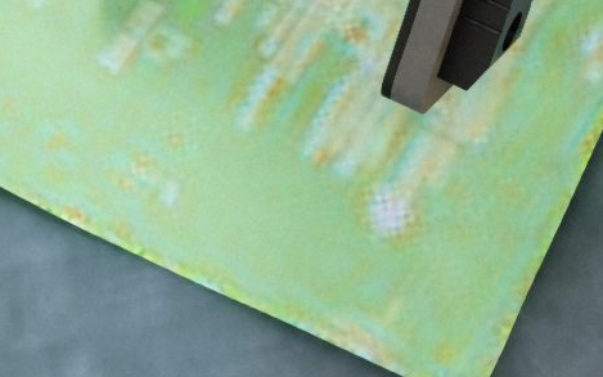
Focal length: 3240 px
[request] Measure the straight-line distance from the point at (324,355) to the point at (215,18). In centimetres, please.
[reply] approx. 5.6cm
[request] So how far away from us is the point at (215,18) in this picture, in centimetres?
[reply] approx. 49.9cm
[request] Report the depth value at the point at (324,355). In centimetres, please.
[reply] approx. 48.5cm
